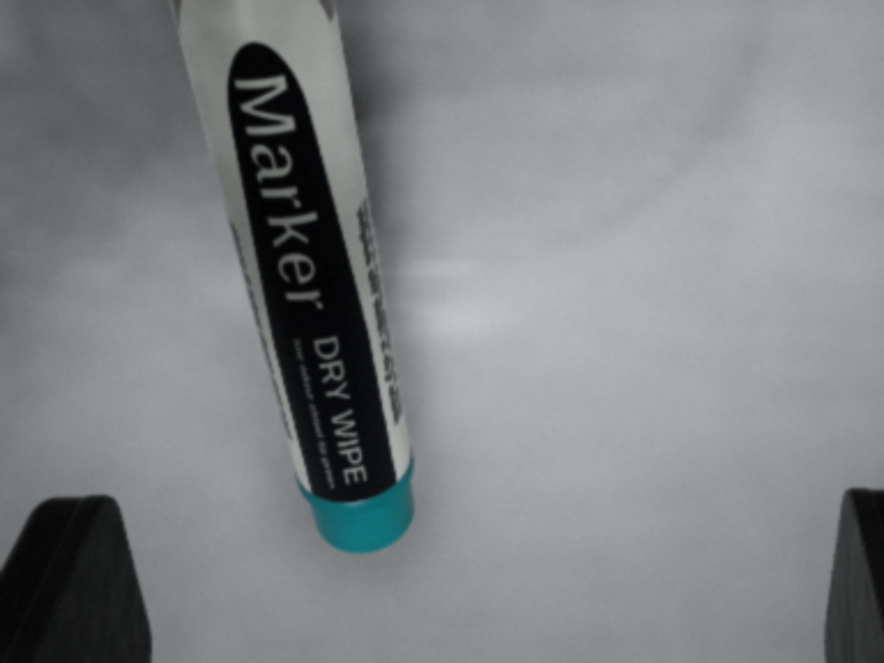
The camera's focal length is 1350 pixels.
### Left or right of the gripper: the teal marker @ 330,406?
left

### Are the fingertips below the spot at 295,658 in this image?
no

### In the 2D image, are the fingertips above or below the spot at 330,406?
below

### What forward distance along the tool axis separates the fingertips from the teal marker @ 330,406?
3.7 centimetres

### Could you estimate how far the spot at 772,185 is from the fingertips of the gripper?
7.3 centimetres

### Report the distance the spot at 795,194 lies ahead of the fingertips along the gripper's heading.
6.3 centimetres

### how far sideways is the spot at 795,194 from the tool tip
right: 3.7 centimetres

